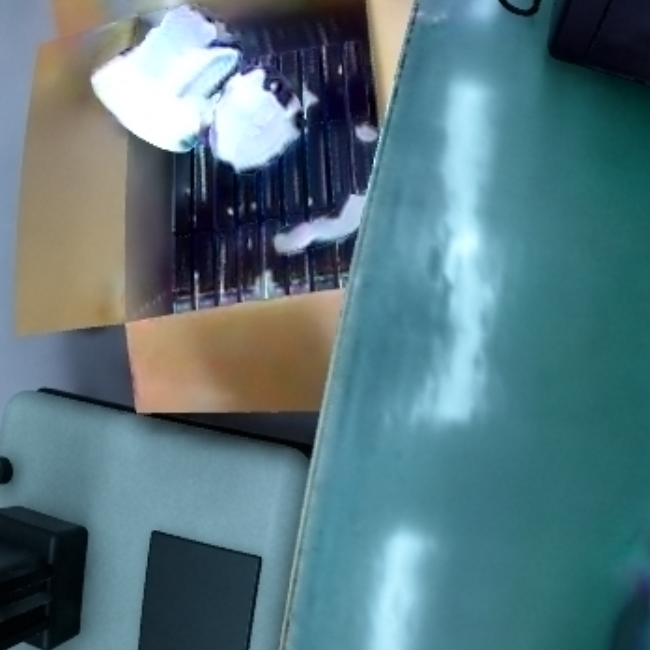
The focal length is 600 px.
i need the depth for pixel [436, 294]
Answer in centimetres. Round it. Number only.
21
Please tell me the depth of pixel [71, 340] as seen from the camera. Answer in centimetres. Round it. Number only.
99
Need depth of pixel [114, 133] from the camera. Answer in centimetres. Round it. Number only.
77
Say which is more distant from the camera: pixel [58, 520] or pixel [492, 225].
pixel [58, 520]
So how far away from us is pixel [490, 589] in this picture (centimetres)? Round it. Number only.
19
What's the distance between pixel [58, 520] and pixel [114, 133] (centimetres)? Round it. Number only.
52
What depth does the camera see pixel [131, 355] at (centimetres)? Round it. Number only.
70
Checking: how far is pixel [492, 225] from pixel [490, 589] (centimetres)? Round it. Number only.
13
